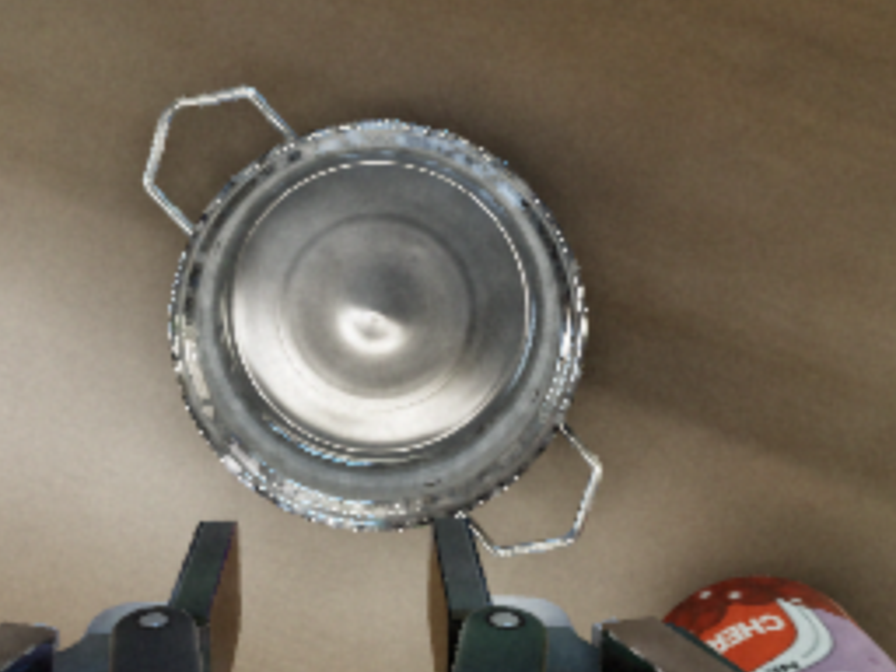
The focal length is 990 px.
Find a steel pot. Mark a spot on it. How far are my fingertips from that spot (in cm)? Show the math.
Where the fingertips would meet: at (334, 568), depth ≈ 18.8 cm
Steel pot: at (456, 309), depth ≈ 26.5 cm
Forward = object depth − fingertip depth = 26.5 − 18.8 = 7.7 cm
Right of the fingertips ≈ 3.1 cm
Down from the fingertips ≈ -4.6 cm
Total distance = √(forward² + right² + down²) = √(7.7² + 3.1² + (-4.6)²) = 9.5 cm
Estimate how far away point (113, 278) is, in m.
0.269
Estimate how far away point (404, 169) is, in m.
0.262
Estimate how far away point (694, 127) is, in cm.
25.9
